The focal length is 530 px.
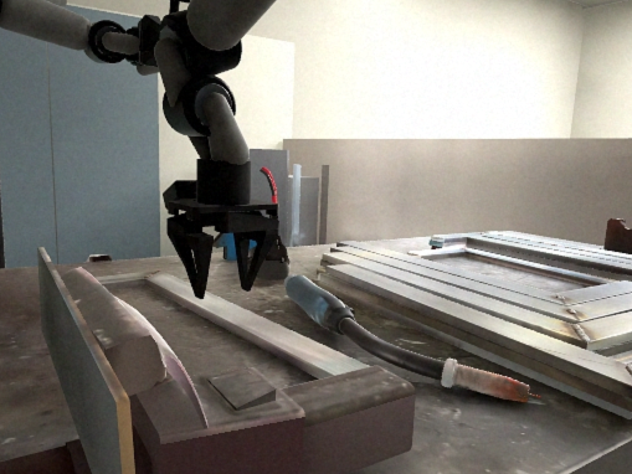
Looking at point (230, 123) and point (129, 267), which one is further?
point (129, 267)

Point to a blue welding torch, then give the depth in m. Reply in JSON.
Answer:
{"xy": [299, 287], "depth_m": 0.621}

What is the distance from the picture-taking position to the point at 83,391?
0.572ft

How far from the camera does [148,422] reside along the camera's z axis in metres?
0.225

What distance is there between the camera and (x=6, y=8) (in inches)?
30.07

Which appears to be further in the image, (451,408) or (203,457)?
(451,408)

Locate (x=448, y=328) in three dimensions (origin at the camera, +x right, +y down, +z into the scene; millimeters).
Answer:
(132, 91, 526)

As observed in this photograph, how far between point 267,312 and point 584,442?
35.8 centimetres

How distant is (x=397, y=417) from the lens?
295mm

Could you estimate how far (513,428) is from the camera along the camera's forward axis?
367 mm

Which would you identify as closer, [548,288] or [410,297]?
[410,297]

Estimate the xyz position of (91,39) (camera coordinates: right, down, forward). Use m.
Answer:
(-0.348, -0.306, 0.836)

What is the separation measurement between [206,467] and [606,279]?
77.3cm

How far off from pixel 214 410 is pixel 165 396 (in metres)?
0.026

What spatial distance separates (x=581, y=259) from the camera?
2.842 ft

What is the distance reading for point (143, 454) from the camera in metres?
0.224

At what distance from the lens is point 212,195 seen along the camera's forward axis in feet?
1.782

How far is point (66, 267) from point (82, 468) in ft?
2.142
